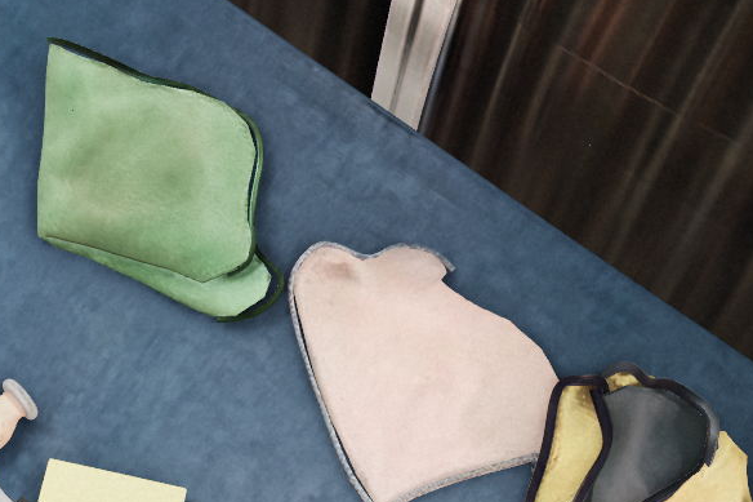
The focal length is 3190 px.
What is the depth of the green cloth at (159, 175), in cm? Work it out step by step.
True span ≈ 14.3 cm
Edge pixels: (116, 270), (199, 89)
Span in pixels = √((199 − 116)² + (270 − 89)²) = 199 px
Distance from the camera = focal length × true span ÷ span in pixels = 3190 × 14.3 ÷ 199 = 229.2 cm
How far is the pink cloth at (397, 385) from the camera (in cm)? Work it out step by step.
True span ≈ 15.8 cm
Edge pixels: (321, 411), (533, 342)
Span in pixels = √((533 − 321)² + (411 − 342)²) = 223 px
Distance from the camera = focal length × true span ÷ span in pixels = 3190 × 15.8 ÷ 223 = 226.0 cm
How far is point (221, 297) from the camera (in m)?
2.260
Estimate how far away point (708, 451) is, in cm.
217.2
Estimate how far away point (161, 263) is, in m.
2.258
